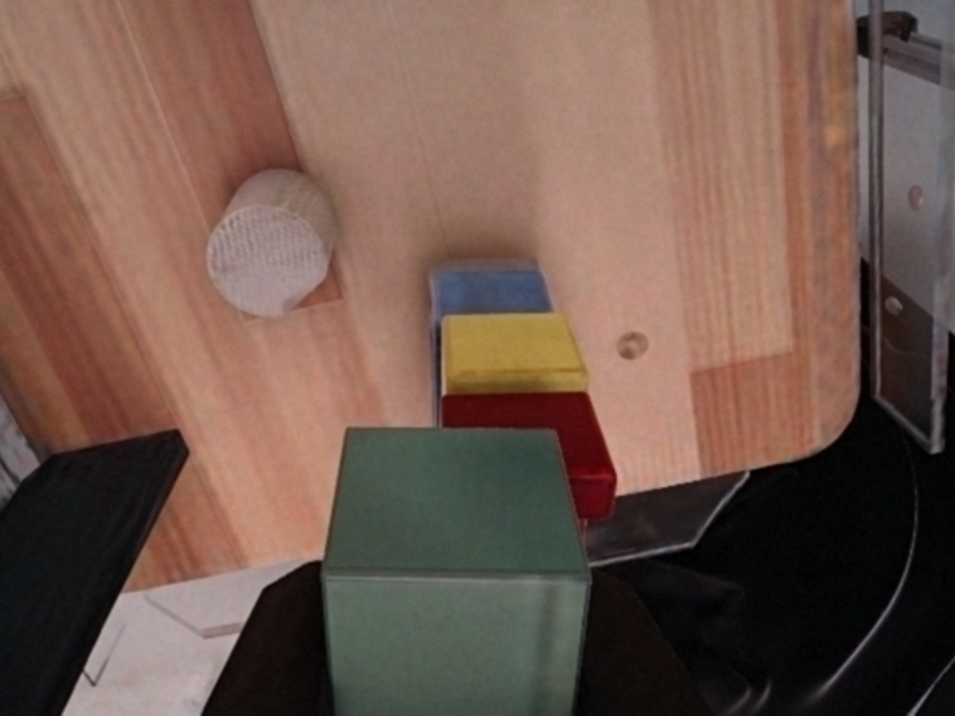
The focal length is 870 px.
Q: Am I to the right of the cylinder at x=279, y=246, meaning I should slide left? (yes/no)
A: Yes.
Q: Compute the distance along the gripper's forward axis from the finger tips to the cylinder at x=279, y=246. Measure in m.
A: 0.100 metres.
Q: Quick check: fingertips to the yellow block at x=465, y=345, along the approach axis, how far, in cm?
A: 6.9 centimetres.
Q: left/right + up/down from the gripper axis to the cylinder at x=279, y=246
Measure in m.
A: Left by 0.037 metres / up by 0.019 metres.
